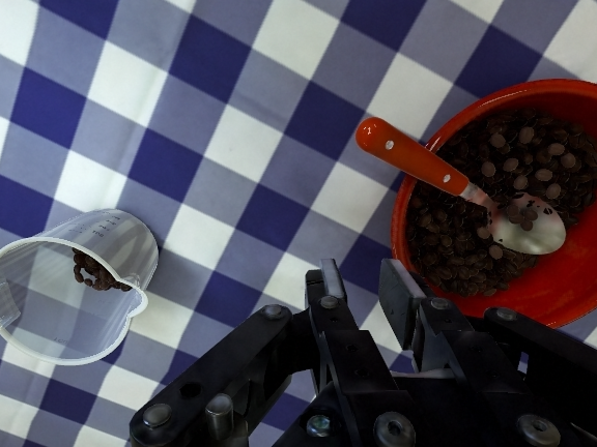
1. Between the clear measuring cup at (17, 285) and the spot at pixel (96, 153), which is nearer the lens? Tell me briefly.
It looks like the clear measuring cup at (17, 285) is nearer.
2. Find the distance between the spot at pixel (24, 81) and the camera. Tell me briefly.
It's 24.9 cm away.
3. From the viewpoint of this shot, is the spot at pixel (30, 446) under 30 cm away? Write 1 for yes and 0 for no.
0
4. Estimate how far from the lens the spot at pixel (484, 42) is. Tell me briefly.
I'd say 25.6 cm.
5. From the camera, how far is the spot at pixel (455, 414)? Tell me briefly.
Close to 8.5 cm.
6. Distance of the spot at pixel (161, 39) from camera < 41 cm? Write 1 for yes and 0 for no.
1
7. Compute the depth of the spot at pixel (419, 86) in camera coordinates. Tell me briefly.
That's 26.3 cm.
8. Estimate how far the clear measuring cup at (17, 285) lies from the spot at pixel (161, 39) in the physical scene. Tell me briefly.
Somewhere around 18.1 cm.
